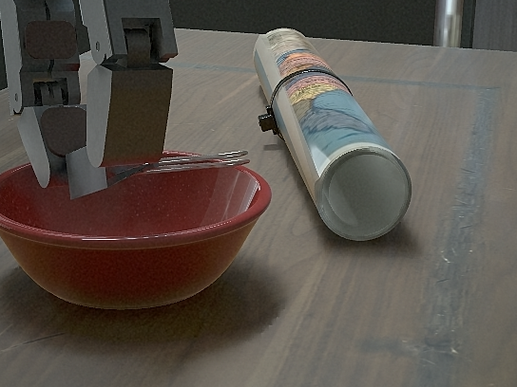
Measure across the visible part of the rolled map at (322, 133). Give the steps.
Physical span ≈ 6.2 cm
Edges: (291, 156), (360, 107)
Span in the image = √((360 - 291)² + (156 - 107)²) = 85 px
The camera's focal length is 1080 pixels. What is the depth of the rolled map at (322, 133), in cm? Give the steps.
Depth = focal length × physical span / span in the image = 1080 × 6.2 / 85 = 78.8 cm
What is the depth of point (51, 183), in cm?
59.5
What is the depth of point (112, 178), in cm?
59.2
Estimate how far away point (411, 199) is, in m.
0.77
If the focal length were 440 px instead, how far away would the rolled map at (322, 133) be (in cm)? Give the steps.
Depth = focal length × physical span / span in the image = 440 × 6.2 / 85 = 32.1 cm
